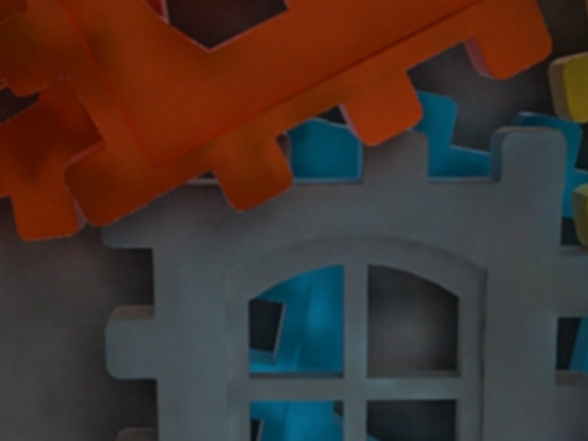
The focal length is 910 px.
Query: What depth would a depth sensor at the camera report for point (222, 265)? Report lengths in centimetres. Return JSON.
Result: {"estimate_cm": 9.6}
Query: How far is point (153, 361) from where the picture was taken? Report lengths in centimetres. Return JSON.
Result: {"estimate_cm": 9.8}
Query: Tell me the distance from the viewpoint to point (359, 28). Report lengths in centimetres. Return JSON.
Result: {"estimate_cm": 8.9}
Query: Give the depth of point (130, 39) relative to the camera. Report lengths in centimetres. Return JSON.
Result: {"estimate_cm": 8.6}
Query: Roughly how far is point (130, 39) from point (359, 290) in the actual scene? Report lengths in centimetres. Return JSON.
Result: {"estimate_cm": 3.5}
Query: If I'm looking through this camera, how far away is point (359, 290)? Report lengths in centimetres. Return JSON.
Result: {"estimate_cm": 9.8}
